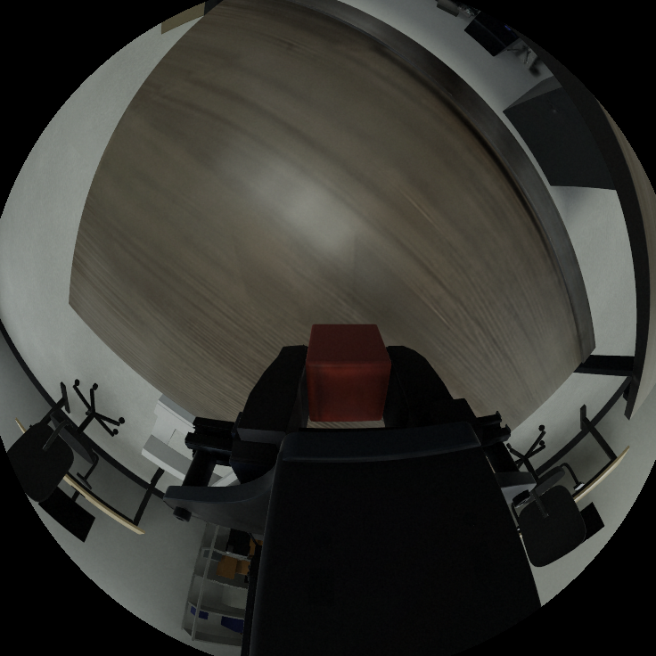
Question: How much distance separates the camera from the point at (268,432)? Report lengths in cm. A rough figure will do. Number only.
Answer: 5

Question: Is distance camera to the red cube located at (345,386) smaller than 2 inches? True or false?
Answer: false

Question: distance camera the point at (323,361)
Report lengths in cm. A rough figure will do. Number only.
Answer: 8

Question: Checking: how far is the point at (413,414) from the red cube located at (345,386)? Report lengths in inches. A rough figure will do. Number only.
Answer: 1

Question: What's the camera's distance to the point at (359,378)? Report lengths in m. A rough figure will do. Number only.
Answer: 0.08

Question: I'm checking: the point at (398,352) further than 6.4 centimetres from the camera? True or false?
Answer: true

